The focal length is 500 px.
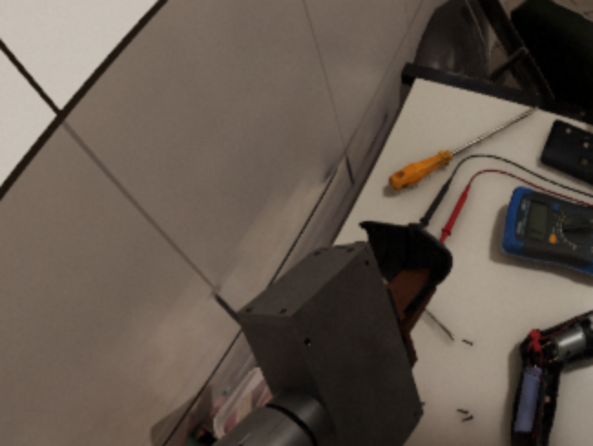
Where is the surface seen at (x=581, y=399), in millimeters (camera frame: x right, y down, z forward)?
(308, 190, 451)

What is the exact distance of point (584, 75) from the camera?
785mm

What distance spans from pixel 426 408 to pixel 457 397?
0.113 ft

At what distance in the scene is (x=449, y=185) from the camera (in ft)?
2.002

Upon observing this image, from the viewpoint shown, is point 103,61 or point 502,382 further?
point 502,382

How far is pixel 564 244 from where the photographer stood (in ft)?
1.655

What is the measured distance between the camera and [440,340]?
0.523m

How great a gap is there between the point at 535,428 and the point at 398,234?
253 mm

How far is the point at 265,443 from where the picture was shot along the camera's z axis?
0.781 feet

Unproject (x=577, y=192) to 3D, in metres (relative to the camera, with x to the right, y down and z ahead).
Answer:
(0.357, -0.028, 0.560)

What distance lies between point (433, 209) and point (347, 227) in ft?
0.356

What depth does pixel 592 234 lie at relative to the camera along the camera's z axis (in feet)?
1.640

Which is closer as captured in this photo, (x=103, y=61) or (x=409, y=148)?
(x=103, y=61)

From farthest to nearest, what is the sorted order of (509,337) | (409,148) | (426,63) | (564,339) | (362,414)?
1. (426,63)
2. (409,148)
3. (509,337)
4. (564,339)
5. (362,414)

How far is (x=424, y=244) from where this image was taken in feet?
1.291

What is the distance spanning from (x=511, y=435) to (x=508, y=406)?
3.7 centimetres

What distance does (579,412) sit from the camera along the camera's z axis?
44.5cm
